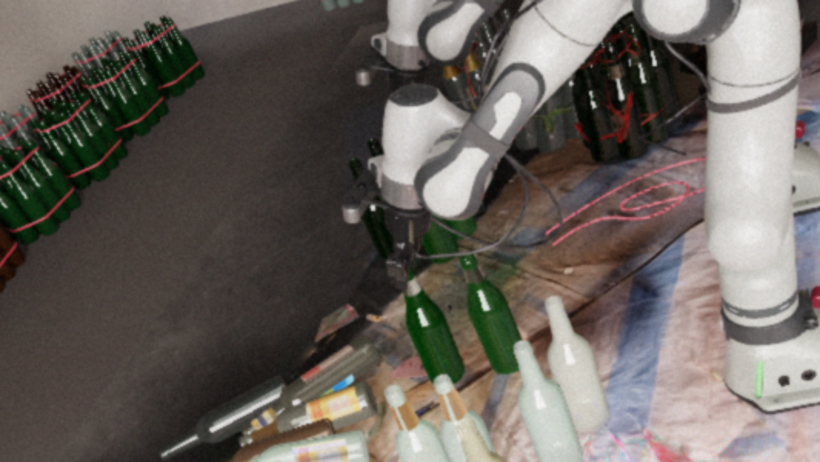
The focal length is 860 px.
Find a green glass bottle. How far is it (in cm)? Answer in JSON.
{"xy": [423, 333], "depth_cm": 151.3}
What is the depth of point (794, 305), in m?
1.27
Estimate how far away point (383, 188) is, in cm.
132.2
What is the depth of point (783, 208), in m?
1.11
